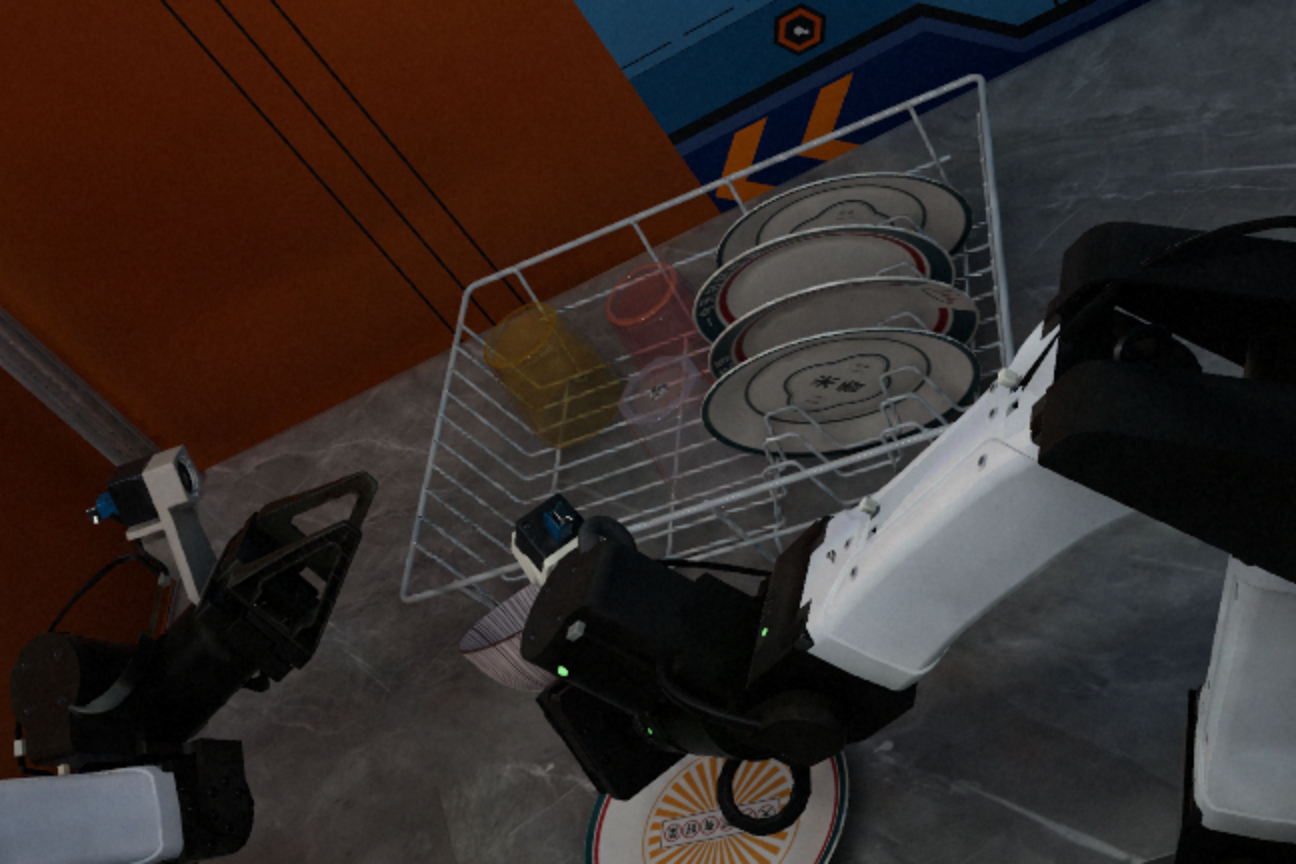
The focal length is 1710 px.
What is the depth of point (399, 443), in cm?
152.7
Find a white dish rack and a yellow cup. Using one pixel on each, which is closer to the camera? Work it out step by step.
White dish rack: pixel (1007, 363), depth ≈ 99.9 cm
Yellow cup: pixel (527, 365), depth ≈ 128.2 cm
Comparison: 99.9 < 128.2
Answer: white dish rack
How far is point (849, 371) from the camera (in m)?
1.099
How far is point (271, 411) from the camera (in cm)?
166.7
